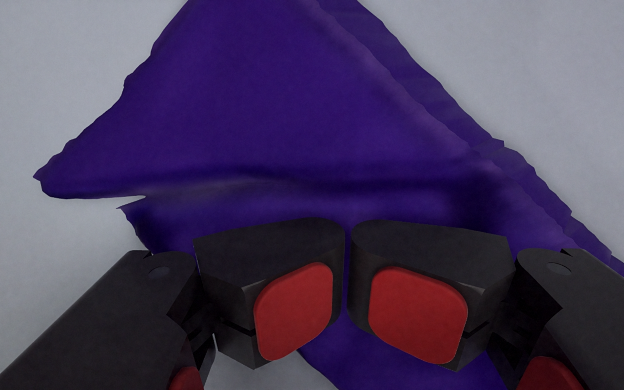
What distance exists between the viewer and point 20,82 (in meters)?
0.147

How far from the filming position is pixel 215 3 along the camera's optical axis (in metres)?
0.133

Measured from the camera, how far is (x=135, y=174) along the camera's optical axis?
13.6 centimetres

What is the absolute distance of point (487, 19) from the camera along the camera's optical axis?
14.8 centimetres

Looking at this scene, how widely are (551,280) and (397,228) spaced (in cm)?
4.7

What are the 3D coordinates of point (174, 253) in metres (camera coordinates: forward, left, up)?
(0.093, 0.046, -0.020)

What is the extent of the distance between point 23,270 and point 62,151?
67 millimetres

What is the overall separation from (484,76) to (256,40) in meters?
0.120

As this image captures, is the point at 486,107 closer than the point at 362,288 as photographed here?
No

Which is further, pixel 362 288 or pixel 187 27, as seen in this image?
pixel 187 27

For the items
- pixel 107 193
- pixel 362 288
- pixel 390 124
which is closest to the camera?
pixel 362 288

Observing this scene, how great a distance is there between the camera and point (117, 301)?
0.074 m

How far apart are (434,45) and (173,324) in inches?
6.69

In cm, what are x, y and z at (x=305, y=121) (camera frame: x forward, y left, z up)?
(12.6, 0.3, 3.4)

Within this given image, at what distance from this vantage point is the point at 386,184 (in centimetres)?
13.0

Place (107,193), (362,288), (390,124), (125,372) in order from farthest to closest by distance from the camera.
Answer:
1. (107,193)
2. (390,124)
3. (362,288)
4. (125,372)

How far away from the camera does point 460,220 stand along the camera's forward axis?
12.8 centimetres

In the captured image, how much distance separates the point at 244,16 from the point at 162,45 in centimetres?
5.1

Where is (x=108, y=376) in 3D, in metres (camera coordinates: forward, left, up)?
(0.056, 0.041, -0.037)

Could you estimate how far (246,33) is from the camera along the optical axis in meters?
0.129

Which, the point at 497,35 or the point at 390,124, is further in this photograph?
the point at 497,35

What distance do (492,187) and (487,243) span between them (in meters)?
0.040

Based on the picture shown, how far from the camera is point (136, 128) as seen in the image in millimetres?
139
